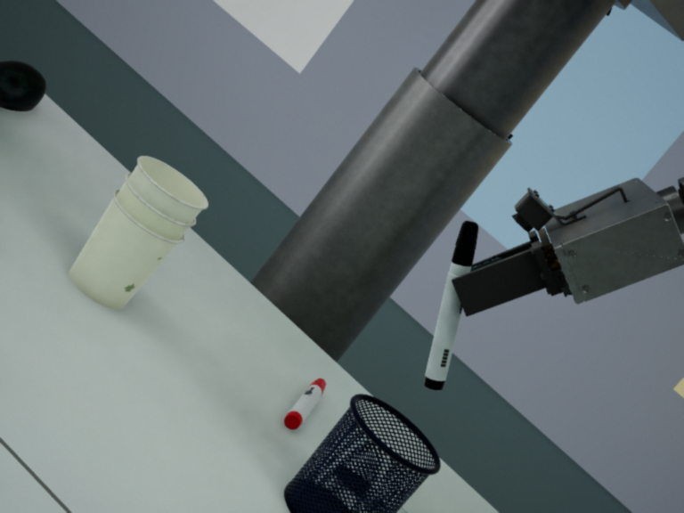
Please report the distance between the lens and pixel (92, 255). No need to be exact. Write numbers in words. one hundred one centimetres
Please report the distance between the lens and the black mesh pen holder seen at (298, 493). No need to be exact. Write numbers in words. ninety-two centimetres
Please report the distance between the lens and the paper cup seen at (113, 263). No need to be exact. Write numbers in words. one hundred centimetres
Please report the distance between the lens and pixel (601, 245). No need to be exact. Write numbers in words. seventy-nine centimetres
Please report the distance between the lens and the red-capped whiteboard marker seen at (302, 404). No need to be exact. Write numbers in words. one hundred eight centimetres
